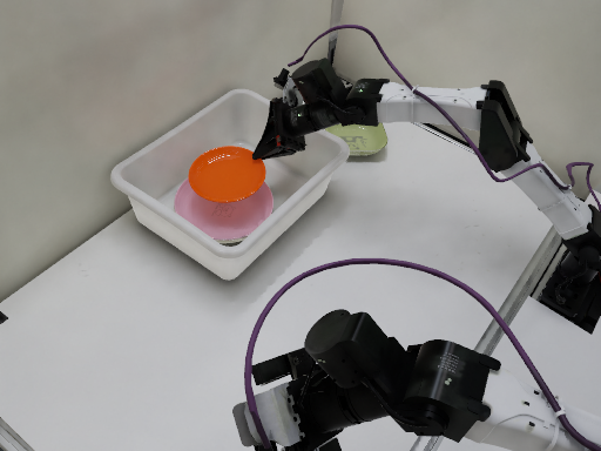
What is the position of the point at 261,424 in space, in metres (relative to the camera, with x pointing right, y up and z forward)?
(-0.037, -0.187, 0.559)

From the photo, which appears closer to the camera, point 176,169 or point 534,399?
point 534,399

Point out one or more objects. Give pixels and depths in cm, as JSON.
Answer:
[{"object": "orange round plate", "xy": [224, 168], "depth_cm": 120.7}]

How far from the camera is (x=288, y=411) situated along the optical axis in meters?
0.616

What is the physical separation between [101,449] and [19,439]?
0.128 meters

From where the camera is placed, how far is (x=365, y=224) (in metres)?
1.255

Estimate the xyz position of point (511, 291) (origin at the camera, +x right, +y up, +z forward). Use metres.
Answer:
(0.421, -0.133, 1.191)

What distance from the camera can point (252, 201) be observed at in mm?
1244

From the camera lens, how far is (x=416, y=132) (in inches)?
58.45

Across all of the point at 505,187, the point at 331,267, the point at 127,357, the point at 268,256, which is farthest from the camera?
the point at 505,187

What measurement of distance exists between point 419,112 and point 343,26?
200 mm

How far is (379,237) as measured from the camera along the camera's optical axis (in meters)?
1.235

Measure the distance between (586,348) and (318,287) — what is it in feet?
1.654

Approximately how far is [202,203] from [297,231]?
0.672 ft

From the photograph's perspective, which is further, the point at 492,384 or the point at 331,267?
the point at 331,267

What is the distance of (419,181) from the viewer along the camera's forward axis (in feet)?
4.474

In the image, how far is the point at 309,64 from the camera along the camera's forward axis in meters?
1.087

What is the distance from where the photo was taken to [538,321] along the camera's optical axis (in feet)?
3.690
